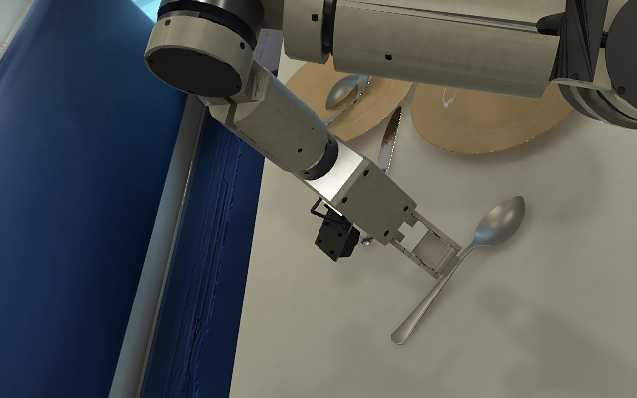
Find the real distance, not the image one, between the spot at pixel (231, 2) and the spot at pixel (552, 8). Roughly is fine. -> 6 inches
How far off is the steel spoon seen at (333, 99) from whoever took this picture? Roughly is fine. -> 40 inches
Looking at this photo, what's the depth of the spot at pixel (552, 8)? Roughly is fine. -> 14 inches
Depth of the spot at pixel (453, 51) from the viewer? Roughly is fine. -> 14 inches
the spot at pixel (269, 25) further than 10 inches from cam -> Yes
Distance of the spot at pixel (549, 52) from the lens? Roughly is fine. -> 14 inches
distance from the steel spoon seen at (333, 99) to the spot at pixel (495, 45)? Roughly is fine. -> 26 inches
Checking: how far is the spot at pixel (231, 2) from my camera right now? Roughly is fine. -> 15 inches
